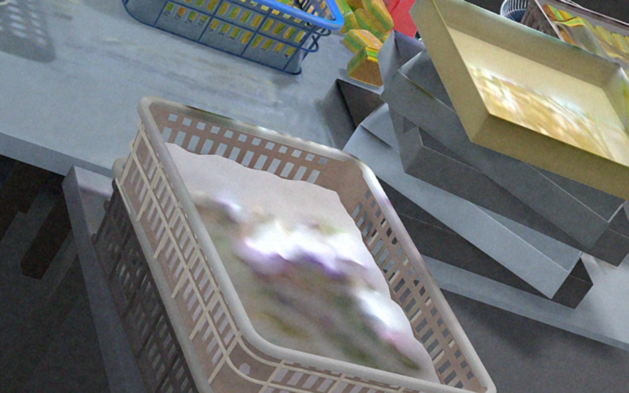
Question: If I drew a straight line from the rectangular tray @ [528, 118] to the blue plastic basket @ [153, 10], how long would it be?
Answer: 0.71 metres.

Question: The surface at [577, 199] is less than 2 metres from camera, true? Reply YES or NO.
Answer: NO.

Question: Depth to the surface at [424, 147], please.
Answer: 4.10 metres.

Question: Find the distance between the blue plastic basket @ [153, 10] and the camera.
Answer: 4.36 metres.

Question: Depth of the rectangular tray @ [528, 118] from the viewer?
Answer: 4.27 metres.

